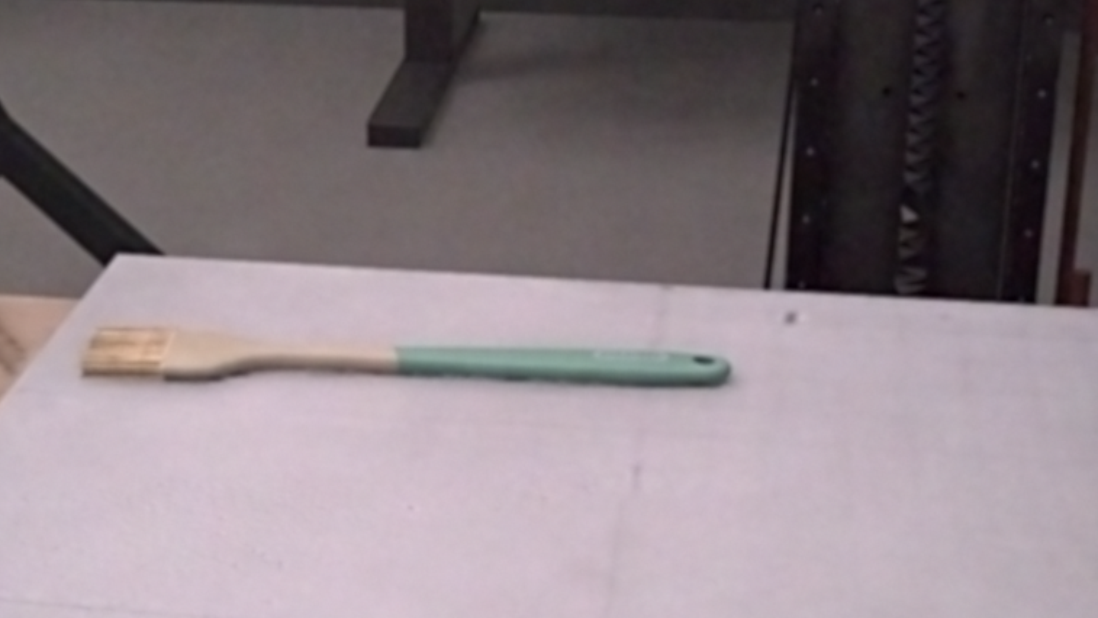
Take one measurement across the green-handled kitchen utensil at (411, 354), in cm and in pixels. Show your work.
Physical size ≈ 19.9 cm
Edge pixels: (83, 352), (715, 356)
Apparent size = sqrt((715 - 83)^2 + (356 - 352)^2) = 632 px
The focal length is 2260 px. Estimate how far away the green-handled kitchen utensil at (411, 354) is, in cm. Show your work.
Distance = focal length * physical size / apparent size = 2260 * 19.9 / 632 = 71.2 cm
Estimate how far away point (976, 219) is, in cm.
128.0
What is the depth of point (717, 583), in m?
0.584
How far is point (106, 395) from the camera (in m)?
0.699
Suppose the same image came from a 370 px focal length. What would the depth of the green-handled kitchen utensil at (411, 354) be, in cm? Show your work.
Distance = focal length * physical size / apparent size = 370 * 19.9 / 632 = 11.7 cm
